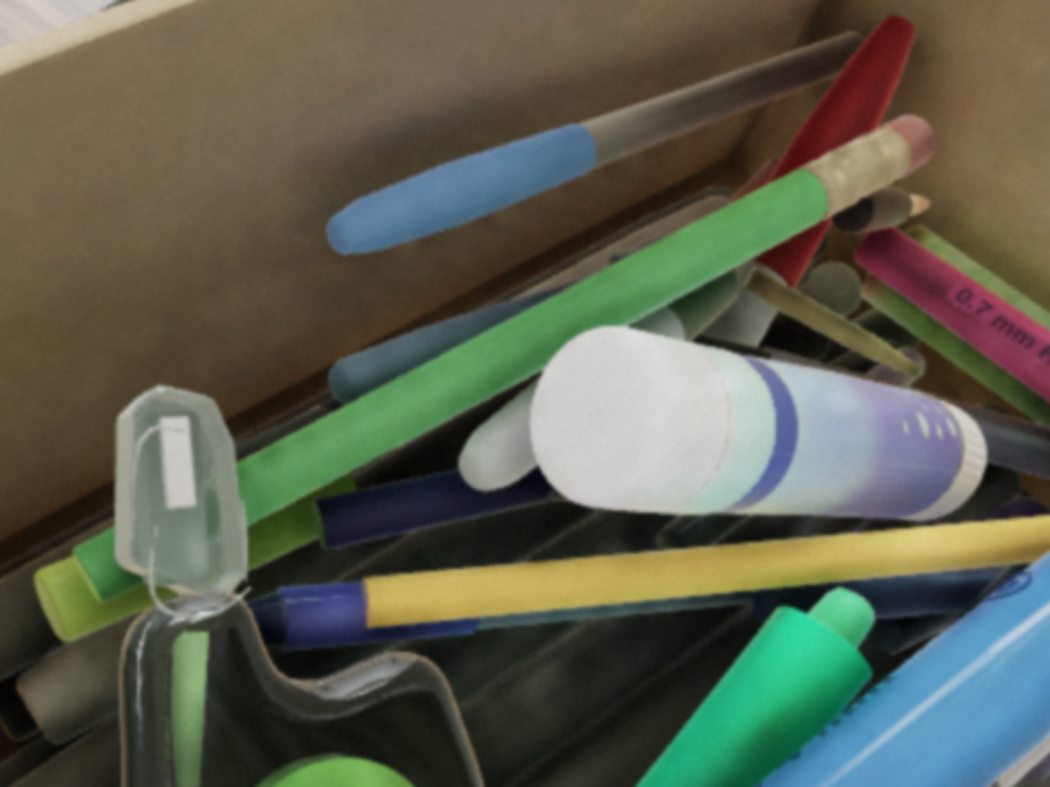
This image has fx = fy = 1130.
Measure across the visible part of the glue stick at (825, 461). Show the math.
True span ≈ 2.1 cm
Edges: (816, 514), (841, 373)
Apparent span = √((841 - 816)² + (514 - 373)²) = 143 px
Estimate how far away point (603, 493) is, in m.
0.133
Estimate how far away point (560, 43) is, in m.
0.186
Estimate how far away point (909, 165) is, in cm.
18.8
